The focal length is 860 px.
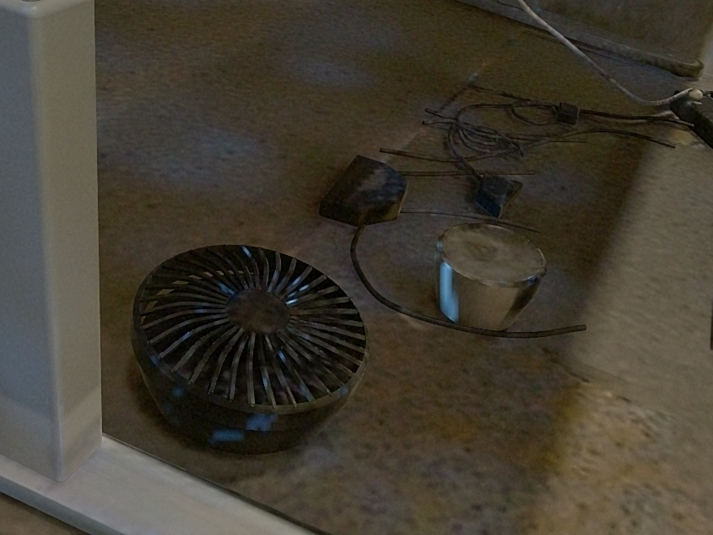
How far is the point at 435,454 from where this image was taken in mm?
756

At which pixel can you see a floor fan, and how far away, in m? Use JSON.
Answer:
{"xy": [224, 343], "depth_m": 0.738}

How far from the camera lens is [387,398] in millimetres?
804

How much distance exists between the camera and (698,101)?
147.0cm

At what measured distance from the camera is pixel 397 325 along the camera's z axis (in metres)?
0.90

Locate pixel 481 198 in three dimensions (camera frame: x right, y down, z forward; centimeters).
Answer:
(16.3, -9.0, 112.0)

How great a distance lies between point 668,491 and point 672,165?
2.330 feet

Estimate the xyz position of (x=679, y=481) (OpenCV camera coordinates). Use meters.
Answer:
(0.294, 0.194, 0.775)

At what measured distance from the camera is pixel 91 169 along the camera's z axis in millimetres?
520

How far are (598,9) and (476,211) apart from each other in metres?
0.86

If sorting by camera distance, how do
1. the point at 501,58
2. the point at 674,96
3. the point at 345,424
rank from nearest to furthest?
the point at 345,424 < the point at 674,96 < the point at 501,58

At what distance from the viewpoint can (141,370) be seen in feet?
2.39

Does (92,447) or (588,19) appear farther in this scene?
(588,19)

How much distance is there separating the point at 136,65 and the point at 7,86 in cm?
90.0

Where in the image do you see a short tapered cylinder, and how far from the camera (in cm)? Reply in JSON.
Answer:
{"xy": [492, 280], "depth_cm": 86.9}

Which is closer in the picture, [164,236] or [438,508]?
[438,508]

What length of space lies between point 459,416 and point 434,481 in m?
0.09

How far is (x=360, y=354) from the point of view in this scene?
30.12 inches

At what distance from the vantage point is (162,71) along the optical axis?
131.8 cm
